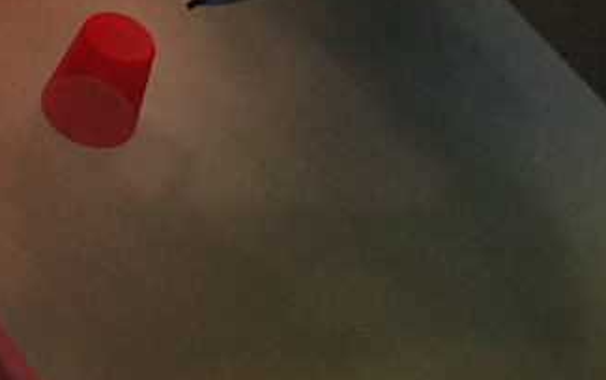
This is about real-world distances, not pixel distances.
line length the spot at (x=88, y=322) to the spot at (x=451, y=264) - 34 centimeters.
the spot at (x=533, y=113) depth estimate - 112 centimeters.
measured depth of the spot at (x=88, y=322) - 71 centimeters.
